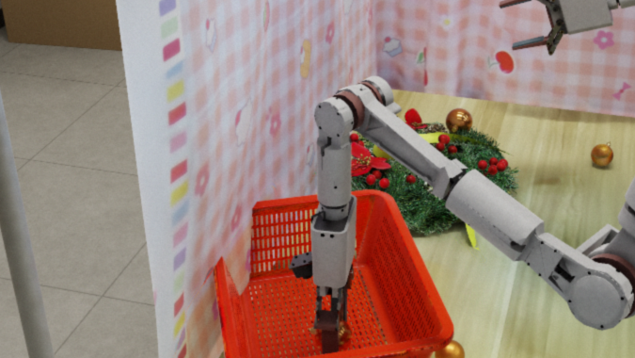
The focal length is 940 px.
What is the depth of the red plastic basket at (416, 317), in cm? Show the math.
Physical span ≈ 27.5 cm
Opposite edges: (218, 314), (434, 284)
Apparent span = sqrt((434 - 218)^2 + (314 - 284)^2) = 218 px
Distance = focal length * physical span / apparent span = 940 * 27.5 / 218 = 118.6 cm
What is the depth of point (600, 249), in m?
0.996
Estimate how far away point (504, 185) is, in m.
1.550
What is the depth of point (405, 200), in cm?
150.6
